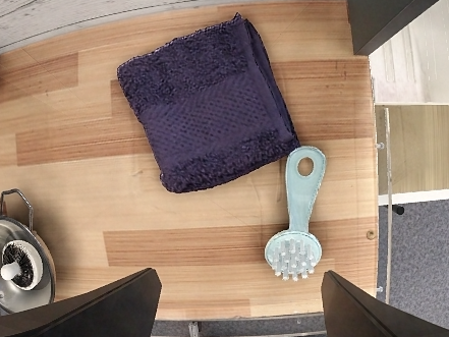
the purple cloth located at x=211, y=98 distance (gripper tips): 151mm
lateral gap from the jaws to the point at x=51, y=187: Left: 174mm
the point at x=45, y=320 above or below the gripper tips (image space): Below
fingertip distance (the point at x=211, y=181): 130mm
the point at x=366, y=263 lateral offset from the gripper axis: Right: 90mm
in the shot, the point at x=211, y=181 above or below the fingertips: Above
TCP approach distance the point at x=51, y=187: 119mm
